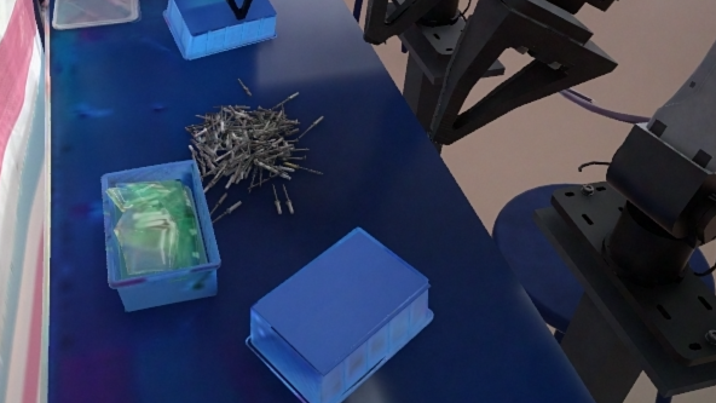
width of the blue plastic bin at (x=328, y=327) in scene: 10.6 cm
the blue plastic bin at (x=328, y=327) span: 15.0 cm
